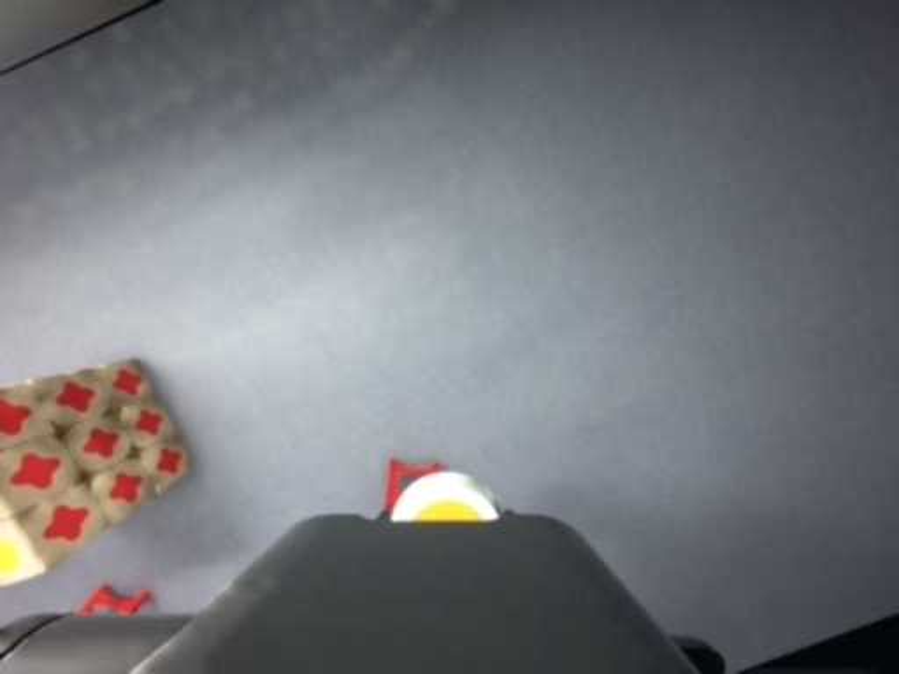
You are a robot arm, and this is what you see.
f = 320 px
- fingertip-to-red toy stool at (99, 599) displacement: 25.3 centimeters left, 12.8 centimeters down and 6.6 centimeters forward.
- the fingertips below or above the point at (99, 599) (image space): Above.
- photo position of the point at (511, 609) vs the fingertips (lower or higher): Lower.
